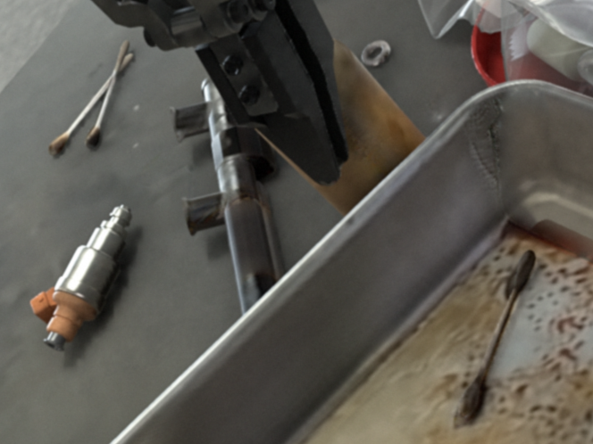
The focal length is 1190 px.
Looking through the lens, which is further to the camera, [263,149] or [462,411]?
[263,149]

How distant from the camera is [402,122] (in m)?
0.47

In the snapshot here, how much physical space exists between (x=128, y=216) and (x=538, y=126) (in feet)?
0.70

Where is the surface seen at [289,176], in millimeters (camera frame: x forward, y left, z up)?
(553, 3, 21)

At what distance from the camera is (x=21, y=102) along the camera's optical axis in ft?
2.33

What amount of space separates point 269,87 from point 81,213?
0.32 meters

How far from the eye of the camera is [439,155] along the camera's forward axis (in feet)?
1.48

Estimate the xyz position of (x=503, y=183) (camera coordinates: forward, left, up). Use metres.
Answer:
(0.469, -0.081, 0.015)

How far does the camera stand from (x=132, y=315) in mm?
555

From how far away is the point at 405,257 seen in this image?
1.488 feet

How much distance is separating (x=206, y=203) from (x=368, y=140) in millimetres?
107

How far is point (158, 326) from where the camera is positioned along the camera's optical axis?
542mm

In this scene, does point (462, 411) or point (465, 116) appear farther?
point (465, 116)

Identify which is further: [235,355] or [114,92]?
[114,92]

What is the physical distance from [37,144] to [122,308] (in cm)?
15.8

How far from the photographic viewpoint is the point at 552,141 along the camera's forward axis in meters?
0.46

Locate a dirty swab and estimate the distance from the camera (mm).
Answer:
(466, 400), 413 mm

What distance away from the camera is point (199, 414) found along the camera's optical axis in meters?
0.42
